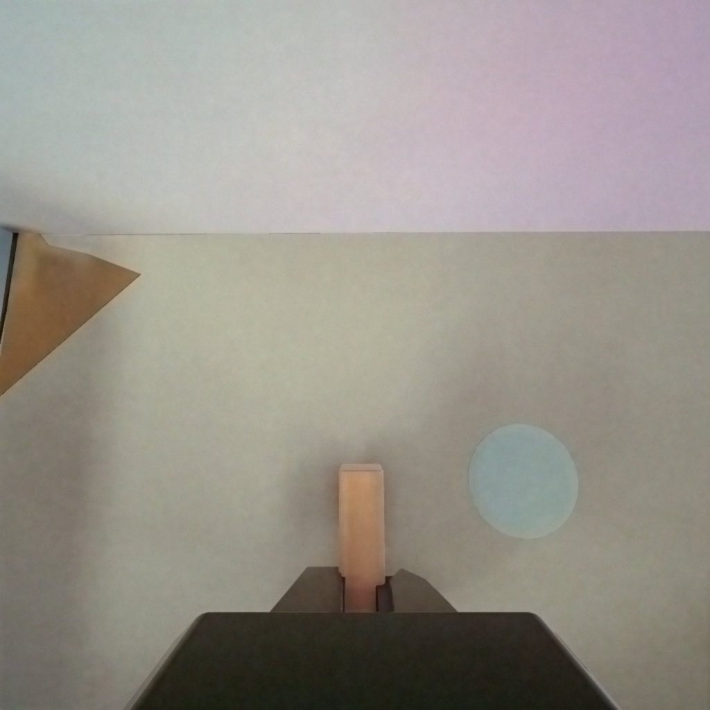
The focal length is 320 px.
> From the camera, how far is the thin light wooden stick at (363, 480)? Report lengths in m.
0.076 m
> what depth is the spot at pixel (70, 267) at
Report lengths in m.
0.109 m
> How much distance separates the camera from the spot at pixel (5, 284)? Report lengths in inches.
4.2 in
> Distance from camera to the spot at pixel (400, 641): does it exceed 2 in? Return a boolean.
False
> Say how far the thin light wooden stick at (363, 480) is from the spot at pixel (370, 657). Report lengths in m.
0.058 m
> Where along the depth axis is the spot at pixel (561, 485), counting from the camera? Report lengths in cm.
10.0 cm
